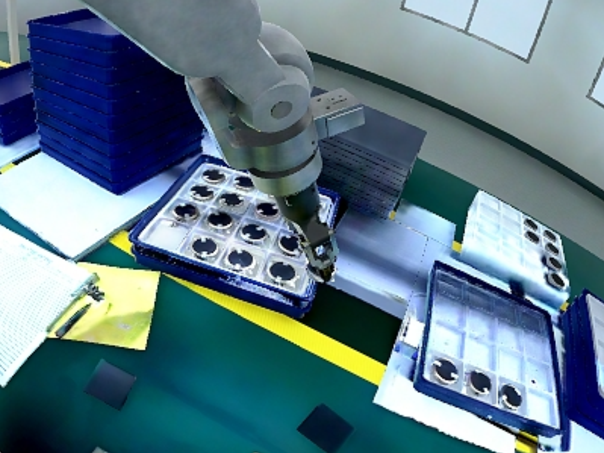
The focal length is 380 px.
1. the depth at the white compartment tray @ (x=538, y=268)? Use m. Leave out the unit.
0.740
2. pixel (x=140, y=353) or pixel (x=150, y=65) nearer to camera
pixel (x=140, y=353)
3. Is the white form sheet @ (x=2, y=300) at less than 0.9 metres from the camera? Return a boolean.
true
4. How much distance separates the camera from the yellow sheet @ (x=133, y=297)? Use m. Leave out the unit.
0.516
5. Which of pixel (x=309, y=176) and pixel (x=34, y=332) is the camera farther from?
pixel (x=34, y=332)
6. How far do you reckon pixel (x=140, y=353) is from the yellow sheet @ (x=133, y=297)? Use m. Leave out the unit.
0.096
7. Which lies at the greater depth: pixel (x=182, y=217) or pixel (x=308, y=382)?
pixel (x=182, y=217)
